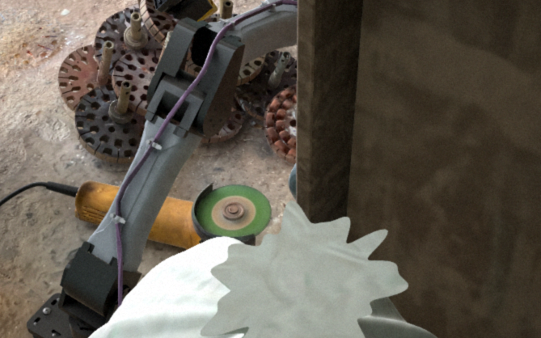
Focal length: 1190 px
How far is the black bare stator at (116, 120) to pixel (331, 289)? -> Approx. 0.98 m.
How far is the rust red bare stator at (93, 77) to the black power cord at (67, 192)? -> Approx. 0.25 m.
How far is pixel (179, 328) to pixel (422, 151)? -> Approx. 0.36 m.
